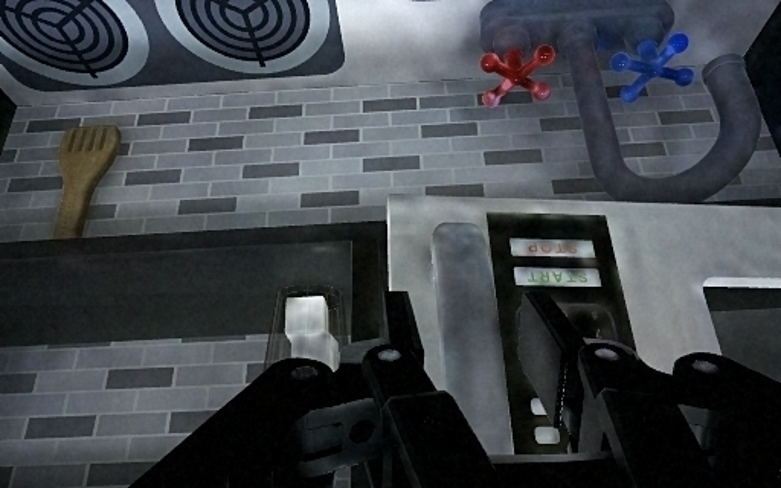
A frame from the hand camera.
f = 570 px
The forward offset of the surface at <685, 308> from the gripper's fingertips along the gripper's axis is three centimetres.
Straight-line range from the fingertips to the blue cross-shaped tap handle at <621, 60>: twenty-seven centimetres.
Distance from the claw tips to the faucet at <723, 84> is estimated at twenty-three centimetres.
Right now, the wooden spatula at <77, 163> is thirty-eight centimetres from the gripper tips.
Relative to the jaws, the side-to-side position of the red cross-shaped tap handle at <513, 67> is seven centimetres to the right.
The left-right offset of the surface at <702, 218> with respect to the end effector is eleven centimetres to the right.
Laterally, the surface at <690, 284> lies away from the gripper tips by nine centimetres to the right.
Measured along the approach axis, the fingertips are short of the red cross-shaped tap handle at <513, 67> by twenty-four centimetres.
